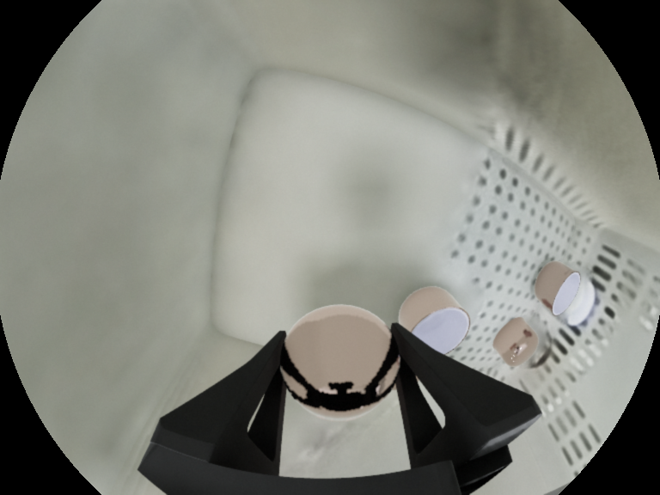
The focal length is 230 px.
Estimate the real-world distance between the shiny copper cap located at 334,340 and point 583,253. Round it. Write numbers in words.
thirty-one centimetres
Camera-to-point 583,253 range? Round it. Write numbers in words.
sixteen centimetres
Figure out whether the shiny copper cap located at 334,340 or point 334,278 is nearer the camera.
the shiny copper cap located at 334,340
